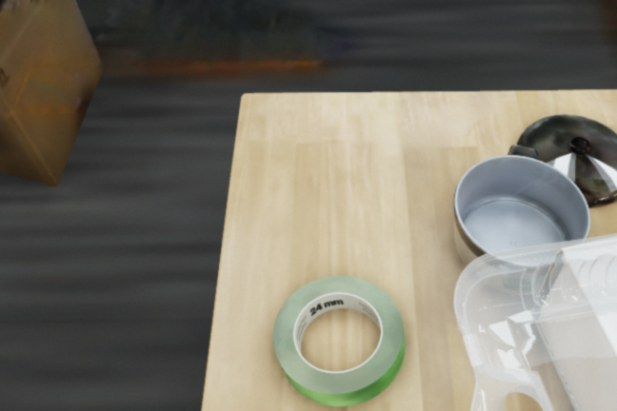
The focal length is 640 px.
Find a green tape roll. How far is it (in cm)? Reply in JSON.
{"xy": [323, 390], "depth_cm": 51.1}
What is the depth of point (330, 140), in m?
0.70
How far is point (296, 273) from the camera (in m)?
0.60
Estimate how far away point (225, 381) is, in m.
0.54
